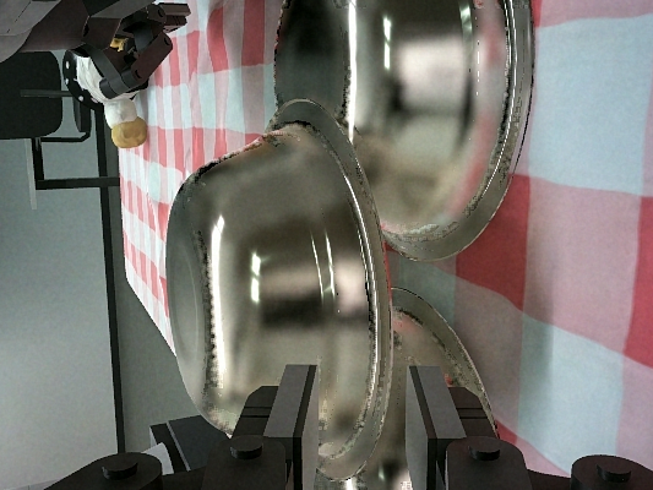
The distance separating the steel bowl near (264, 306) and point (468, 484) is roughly 106 mm.
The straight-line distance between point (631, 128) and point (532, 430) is 95 mm.
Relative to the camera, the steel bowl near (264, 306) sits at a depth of 200 mm.
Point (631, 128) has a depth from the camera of 166 mm.
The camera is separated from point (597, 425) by 185 mm.
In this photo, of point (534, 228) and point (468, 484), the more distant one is point (534, 228).
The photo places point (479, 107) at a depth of 206 mm.
